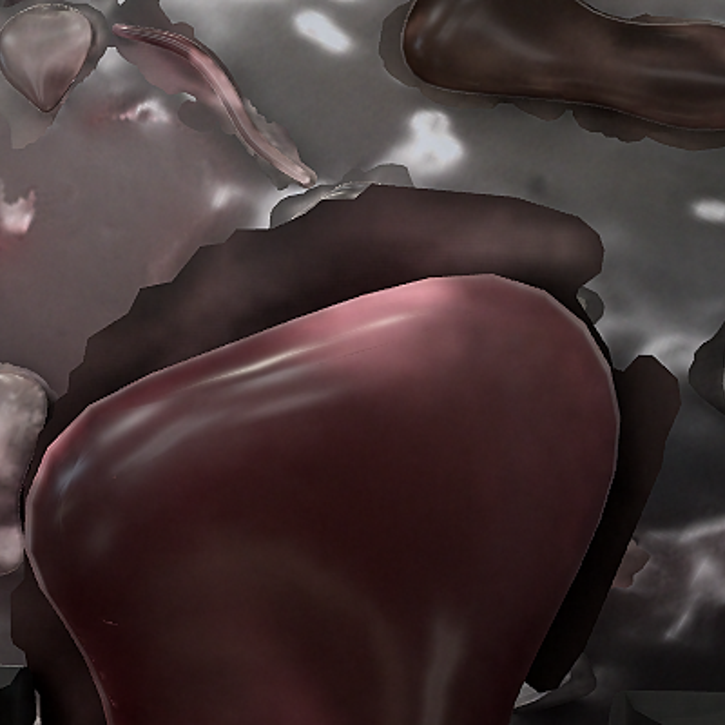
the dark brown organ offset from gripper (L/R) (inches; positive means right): +2.6
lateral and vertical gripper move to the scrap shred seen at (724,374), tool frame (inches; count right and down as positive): +4.1, +0.5
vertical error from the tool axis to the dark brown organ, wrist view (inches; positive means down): -2.7
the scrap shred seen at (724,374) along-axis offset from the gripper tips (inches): 8.3
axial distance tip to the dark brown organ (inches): 8.4
